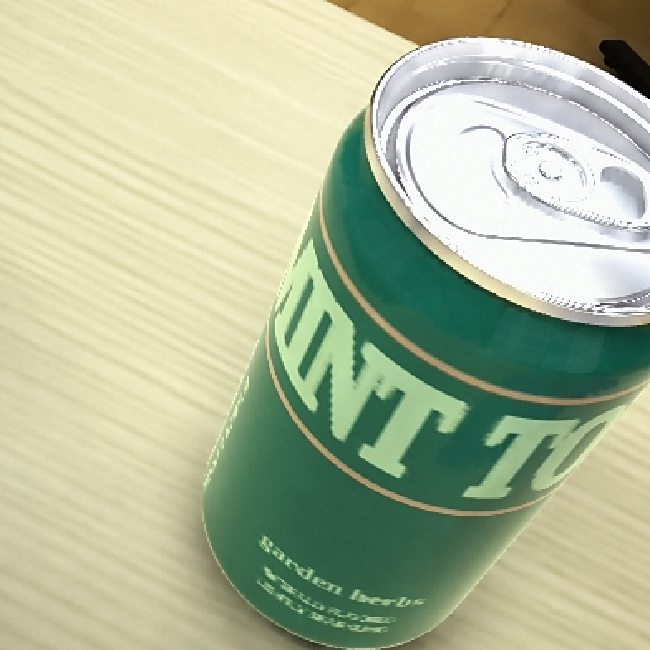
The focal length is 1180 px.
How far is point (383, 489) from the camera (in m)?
0.180
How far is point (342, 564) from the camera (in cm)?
19.8
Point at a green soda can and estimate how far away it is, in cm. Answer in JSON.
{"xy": [392, 357], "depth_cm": 16.1}
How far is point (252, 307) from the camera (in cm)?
27.7
